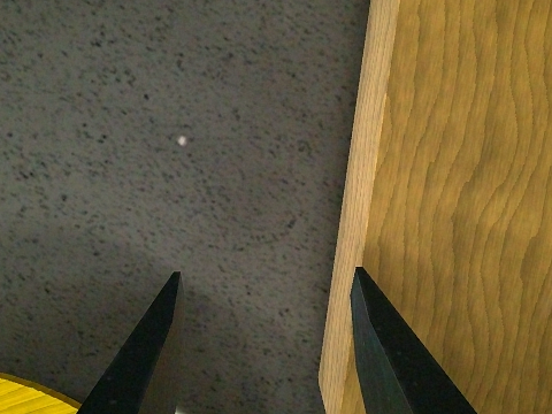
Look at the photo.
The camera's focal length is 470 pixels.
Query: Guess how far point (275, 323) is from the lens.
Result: Approximately 18.5cm.
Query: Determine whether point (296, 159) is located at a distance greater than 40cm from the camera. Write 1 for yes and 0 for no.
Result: 0
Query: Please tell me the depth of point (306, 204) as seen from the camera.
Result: Approximately 18.1cm.
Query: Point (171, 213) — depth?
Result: Approximately 18.0cm.
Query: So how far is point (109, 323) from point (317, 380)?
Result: Approximately 8.4cm.
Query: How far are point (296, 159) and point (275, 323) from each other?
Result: Approximately 6.4cm.
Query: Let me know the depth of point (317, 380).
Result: Approximately 18.4cm.
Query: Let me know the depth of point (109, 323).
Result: Approximately 18.3cm.
